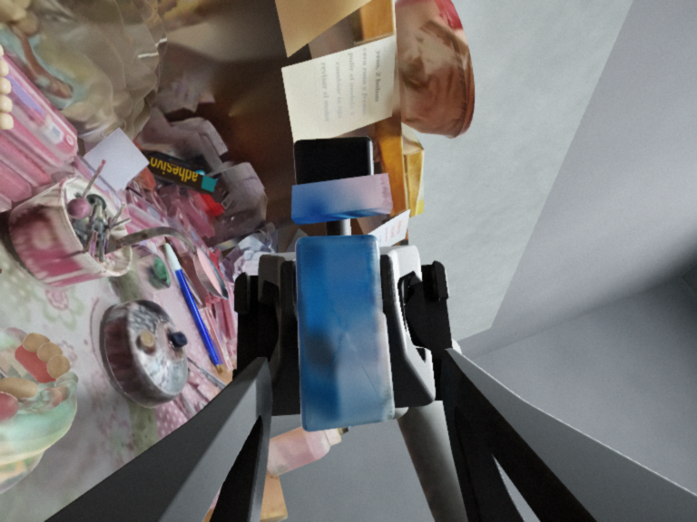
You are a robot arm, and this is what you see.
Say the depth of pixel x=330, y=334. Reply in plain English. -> About 4.4 inches from the camera.
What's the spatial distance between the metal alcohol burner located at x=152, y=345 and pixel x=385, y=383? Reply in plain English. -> Roughly 10.4 inches.
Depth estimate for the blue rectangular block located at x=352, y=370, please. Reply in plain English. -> Close to 4.5 inches.
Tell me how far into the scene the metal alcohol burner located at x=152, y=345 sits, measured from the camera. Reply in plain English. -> About 12.7 inches from the camera.
